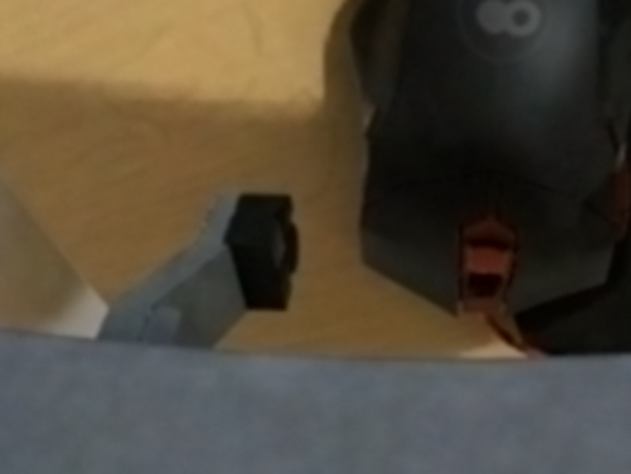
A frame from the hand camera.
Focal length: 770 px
estimated 3D distance, the black mouse located at (522, 106) to the point at (319, 341): 14.2 cm.
the point at (503, 185) / the point at (161, 439) distance: 9.0 cm.
the black mouse located at (522, 106) depth value: 14.5 cm.
nearest to cam (the point at (393, 446)|the point at (75, 288)): The point at (393, 446).
depth reading for the point at (342, 405): 10.1 cm.
the point at (319, 341) distance from lens: 26.7 cm.
true distance the point at (75, 288) to the point at (393, 446): 66.9 cm.
camera depth of the point at (161, 439): 10.0 cm.
